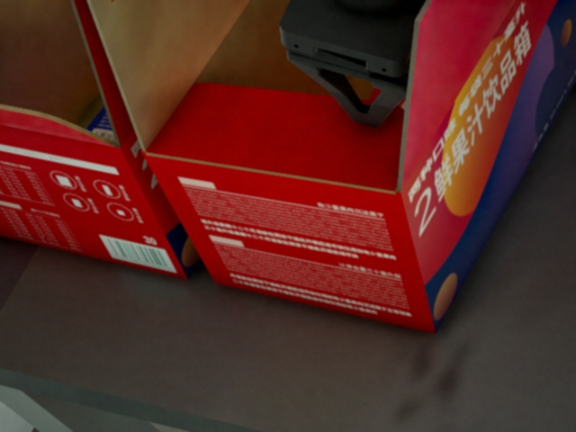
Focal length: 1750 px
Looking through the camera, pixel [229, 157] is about 94.5 cm away.
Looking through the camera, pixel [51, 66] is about 113.5 cm away.
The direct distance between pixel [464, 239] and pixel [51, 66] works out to 30.9 cm.
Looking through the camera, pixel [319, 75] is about 88.4 cm away.
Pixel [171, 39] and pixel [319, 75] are 10.6 cm apart.
